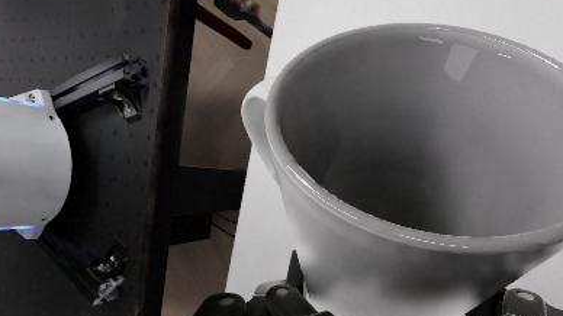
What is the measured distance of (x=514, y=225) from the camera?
3.77 inches

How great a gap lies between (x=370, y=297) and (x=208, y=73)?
142.5 cm

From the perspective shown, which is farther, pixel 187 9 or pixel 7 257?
pixel 7 257

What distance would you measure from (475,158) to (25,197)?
1.445 ft

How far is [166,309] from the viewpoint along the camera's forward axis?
143.9 centimetres

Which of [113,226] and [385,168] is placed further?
[113,226]

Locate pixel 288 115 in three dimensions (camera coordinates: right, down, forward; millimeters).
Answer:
(3, -12, 96)

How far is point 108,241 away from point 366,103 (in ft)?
1.311

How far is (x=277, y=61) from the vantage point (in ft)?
1.147

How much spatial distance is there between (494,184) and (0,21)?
73.9 cm

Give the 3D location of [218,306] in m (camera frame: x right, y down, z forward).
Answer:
(-0.020, 0.049, 0.103)

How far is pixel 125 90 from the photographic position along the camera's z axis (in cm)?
38.5

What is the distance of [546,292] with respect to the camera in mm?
212

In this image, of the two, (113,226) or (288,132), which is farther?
(113,226)

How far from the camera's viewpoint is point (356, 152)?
141 mm

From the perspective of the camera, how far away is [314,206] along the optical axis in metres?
0.066

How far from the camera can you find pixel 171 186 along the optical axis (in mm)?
407

